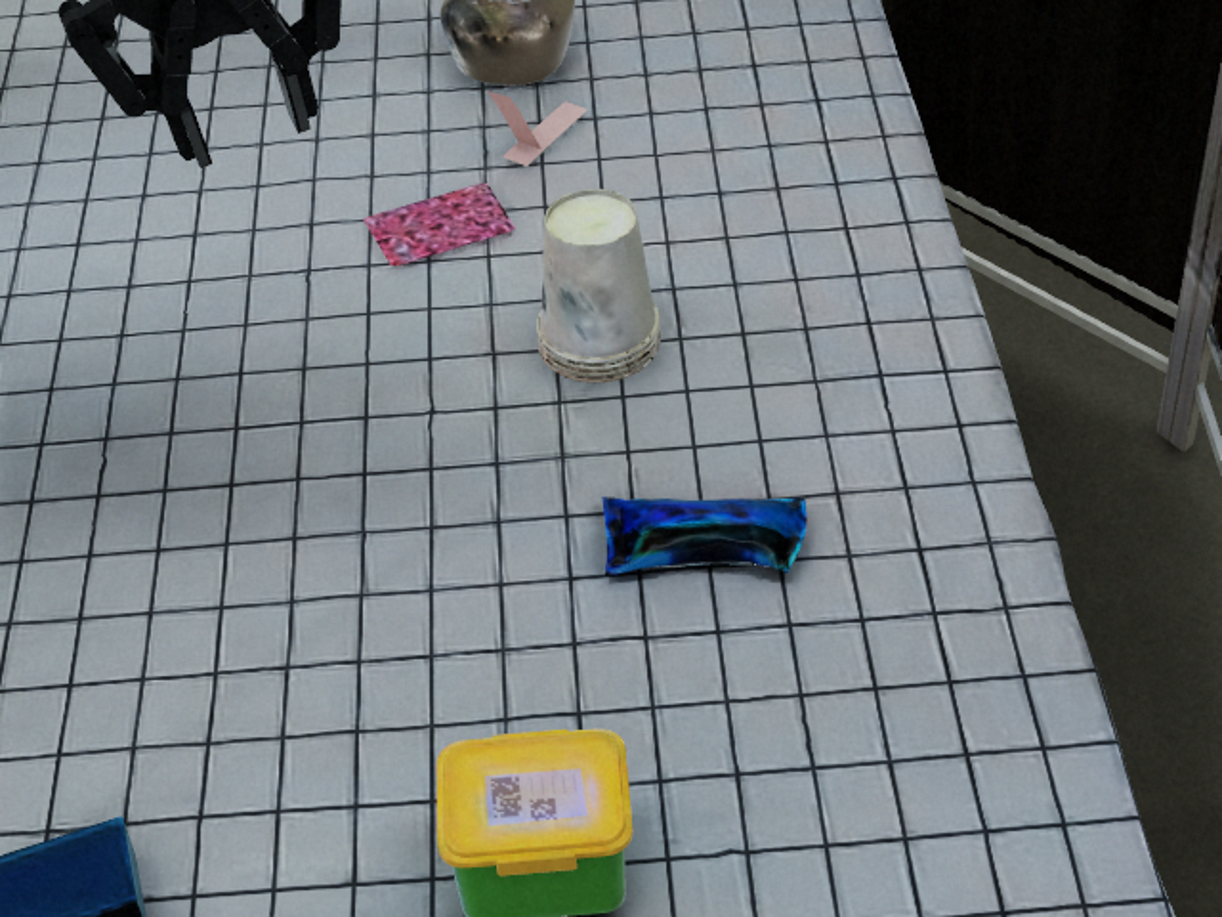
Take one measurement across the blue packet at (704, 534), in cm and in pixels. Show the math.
True size ≈ 10.7 cm
Endpoints: (607, 536), (805, 532)
Apparent size = √((805 - 607)² + (536 - 532)²) = 198 px
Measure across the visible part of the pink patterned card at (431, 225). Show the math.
True size ≈ 8.4 cm
Endpoints: (378, 242), (502, 205)
Apparent size = √((502 - 378)² + (242 - 205)²) = 129 px
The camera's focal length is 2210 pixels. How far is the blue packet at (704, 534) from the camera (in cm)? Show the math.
Distance = focal length · true size / apparent size = 2210 · 10.7 / 198 = 119.4 cm
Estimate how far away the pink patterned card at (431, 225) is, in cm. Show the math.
Distance = focal length · true size / apparent size = 2210 · 8.4 / 129 = 143.9 cm
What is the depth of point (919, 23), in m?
2.25
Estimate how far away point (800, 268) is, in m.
1.37
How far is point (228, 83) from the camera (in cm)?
155.5
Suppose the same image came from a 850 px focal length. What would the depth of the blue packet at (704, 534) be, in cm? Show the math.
Distance = focal length · true size / apparent size = 850 · 10.7 / 198 = 45.9 cm
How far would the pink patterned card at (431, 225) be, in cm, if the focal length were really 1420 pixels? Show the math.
Distance = focal length · true size / apparent size = 1420 · 8.4 / 129 = 92.5 cm
